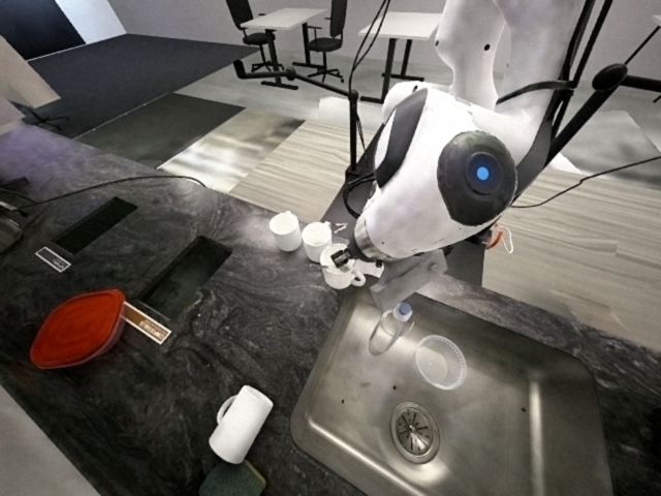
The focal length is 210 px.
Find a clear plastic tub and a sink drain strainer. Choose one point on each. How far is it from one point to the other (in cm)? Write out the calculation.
Clear plastic tub: pixel (442, 373), depth ≈ 56.4 cm
Sink drain strainer: pixel (417, 431), depth ≈ 52.2 cm
Gap across the image ≈ 14.4 cm
Depth gap = 56.4 - 52.2 = 4.2 cm
Distance = sqrt(gap across the image^2 + depth gap^2) = sqrt(14.4^2 + 4.2^2) = 15.0 cm
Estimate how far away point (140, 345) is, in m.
0.496
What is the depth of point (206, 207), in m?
0.750
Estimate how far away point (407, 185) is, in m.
0.183
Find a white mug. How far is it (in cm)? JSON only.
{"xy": [345, 279], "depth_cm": 47.3}
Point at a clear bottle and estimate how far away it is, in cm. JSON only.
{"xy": [392, 329], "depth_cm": 41.5}
